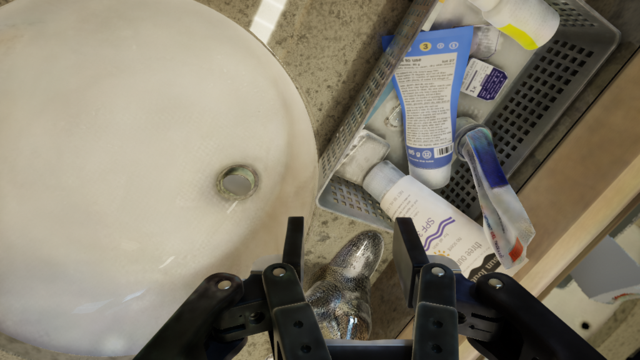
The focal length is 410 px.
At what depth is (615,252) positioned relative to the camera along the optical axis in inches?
11.27

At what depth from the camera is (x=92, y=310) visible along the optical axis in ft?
1.687

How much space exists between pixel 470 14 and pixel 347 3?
0.349 ft

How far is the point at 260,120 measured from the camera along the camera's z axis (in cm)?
50.4

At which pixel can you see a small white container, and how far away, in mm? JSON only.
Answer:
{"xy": [519, 20], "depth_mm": 303}

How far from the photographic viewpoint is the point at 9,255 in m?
0.459

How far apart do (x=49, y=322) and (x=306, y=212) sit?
33.0 cm

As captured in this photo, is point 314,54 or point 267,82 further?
point 267,82

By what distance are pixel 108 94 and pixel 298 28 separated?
24.2cm

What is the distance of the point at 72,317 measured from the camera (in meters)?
0.497

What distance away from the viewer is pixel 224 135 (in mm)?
508

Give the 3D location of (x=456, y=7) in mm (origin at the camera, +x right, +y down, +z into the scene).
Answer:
(112, -141, 336)

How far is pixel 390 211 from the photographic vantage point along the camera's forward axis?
36.8 cm

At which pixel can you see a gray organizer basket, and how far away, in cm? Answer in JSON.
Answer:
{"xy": [577, 35], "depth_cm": 34.2}

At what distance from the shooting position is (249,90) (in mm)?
478

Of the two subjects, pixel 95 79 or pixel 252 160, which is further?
pixel 252 160

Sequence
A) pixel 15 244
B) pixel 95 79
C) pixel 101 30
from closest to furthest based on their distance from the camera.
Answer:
1. pixel 101 30
2. pixel 95 79
3. pixel 15 244

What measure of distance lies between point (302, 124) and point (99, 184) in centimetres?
26.3

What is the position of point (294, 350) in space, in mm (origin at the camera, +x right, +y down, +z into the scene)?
(-7, 45, 108)
